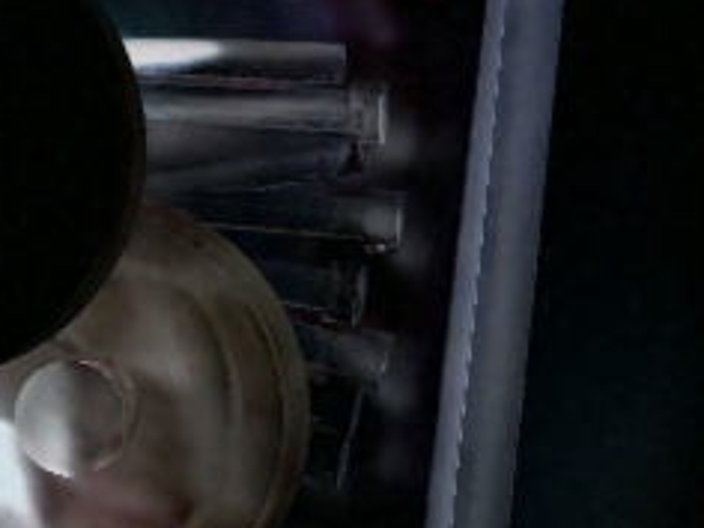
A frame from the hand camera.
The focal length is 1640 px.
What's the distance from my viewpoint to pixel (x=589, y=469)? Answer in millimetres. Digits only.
301
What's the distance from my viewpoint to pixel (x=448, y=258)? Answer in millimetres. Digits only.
297
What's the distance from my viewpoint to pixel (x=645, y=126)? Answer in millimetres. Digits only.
295
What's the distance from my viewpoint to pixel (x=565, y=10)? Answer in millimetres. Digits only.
297
